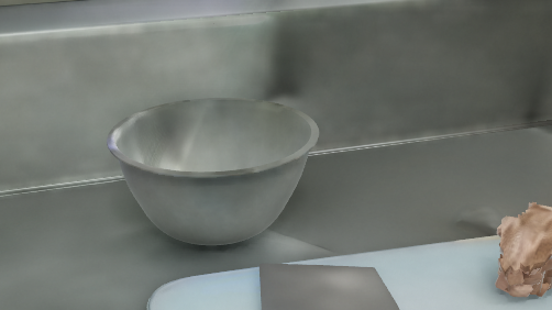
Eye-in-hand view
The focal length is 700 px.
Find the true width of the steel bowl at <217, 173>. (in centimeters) About 13.5 centimeters, judging by the image.
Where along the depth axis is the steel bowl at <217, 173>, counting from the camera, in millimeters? About 482 millimeters.
